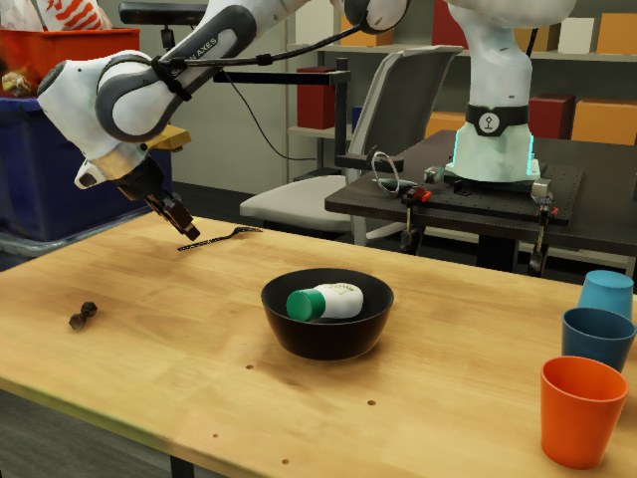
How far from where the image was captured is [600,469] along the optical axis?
1.907 feet

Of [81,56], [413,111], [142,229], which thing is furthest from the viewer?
[413,111]

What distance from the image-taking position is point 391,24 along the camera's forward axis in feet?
3.044

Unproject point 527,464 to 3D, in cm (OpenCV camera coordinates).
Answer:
(20.0, 21.7, 58.7)

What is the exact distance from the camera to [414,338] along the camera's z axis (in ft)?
2.681

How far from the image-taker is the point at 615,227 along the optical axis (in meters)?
1.046

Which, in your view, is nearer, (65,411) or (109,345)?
(65,411)

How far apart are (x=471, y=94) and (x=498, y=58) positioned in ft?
0.285

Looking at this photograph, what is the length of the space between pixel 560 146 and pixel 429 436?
1.301 metres

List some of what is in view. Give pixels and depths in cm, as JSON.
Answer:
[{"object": "orange cup", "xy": [581, 406], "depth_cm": 54.8}, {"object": "white bottle", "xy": [342, 299], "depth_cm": 78.0}, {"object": "black fork", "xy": [213, 240], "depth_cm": 114.4}]

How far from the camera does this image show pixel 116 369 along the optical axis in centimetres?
73.8

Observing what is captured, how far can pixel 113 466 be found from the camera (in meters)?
1.646

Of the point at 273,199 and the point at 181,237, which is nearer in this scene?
the point at 181,237

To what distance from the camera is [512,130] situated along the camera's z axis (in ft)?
3.778

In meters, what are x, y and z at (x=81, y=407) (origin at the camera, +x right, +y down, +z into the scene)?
(-0.259, 0.184, 0.668)

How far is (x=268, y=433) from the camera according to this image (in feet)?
2.061

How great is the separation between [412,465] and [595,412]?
17.4 cm

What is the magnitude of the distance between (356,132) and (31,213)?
96.3 cm
